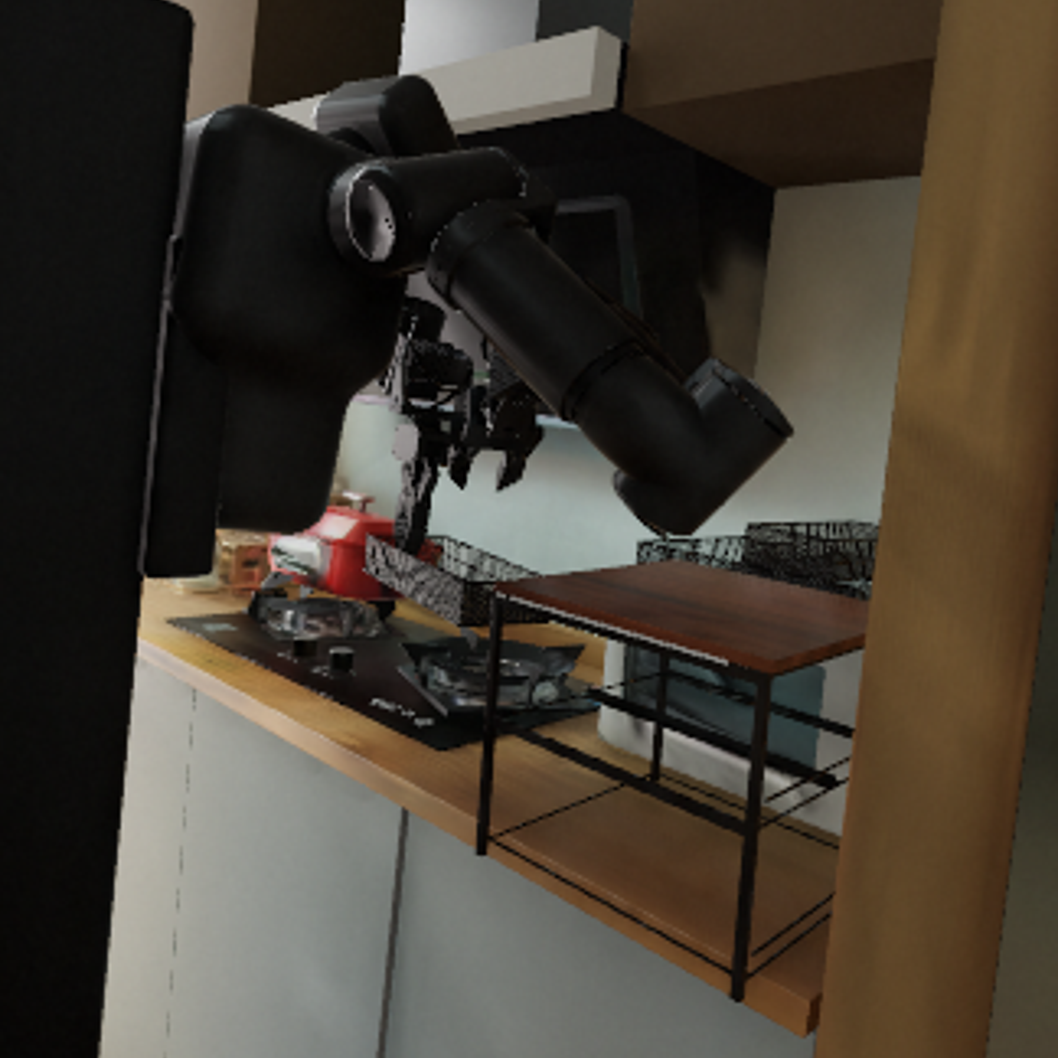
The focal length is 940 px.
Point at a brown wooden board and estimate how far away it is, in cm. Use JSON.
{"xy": [795, 625], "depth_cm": 82.6}
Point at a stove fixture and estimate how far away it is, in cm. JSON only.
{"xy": [426, 651], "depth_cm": 137.2}
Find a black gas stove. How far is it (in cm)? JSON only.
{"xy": [259, 644], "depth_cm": 152.9}
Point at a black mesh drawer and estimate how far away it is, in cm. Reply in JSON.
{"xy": [452, 569], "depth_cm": 126.7}
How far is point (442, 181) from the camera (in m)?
0.743
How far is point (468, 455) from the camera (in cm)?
110.5
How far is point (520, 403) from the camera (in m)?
0.953
